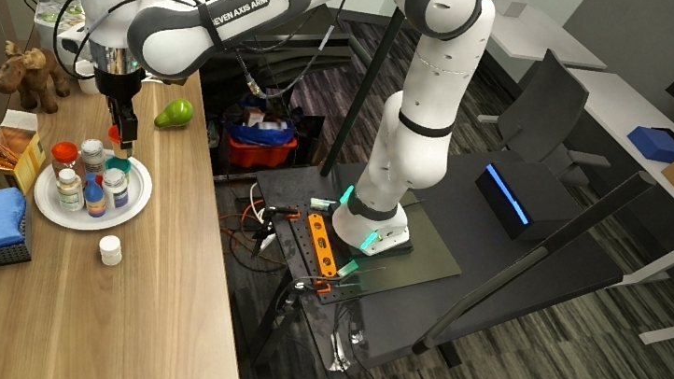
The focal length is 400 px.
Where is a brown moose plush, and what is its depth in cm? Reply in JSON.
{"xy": [30, 68], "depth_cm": 83.2}
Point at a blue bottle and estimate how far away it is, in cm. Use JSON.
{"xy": [91, 203], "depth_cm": 77.0}
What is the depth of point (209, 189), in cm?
92.7
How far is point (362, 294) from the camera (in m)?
1.021
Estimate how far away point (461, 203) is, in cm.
136.4
